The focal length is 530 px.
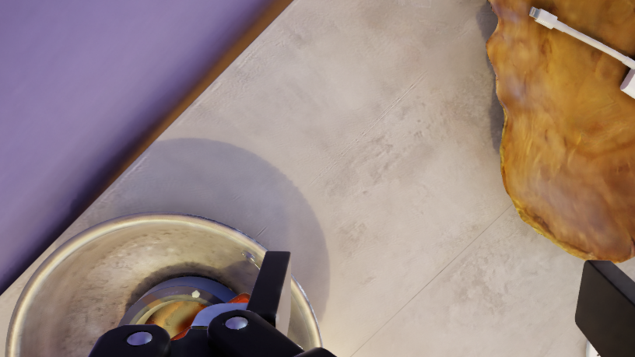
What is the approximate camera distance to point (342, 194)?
1.316ft

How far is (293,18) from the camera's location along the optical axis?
1.278 feet

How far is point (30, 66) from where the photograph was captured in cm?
21.8

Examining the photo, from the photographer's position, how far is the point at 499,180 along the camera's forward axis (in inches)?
15.66

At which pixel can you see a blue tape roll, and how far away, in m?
(173,292), 0.382 m

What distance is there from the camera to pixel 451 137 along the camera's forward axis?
1.297 ft

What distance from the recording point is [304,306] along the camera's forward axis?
33.1 centimetres

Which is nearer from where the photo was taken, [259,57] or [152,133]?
[259,57]

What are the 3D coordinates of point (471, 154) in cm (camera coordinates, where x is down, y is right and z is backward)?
(-1.8, 11.6, -39.6)

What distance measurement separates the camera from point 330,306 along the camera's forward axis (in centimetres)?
41.0

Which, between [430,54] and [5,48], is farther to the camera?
[430,54]

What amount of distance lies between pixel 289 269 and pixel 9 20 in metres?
0.129

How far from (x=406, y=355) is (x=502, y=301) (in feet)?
0.281

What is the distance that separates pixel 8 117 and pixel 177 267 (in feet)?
0.639

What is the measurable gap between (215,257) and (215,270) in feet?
0.047

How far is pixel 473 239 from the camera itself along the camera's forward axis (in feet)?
1.320

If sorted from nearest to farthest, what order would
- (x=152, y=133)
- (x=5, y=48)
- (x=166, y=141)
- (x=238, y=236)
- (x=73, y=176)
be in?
(x=5, y=48)
(x=238, y=236)
(x=73, y=176)
(x=166, y=141)
(x=152, y=133)

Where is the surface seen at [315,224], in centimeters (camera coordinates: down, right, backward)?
(3.5, -0.1, -40.4)
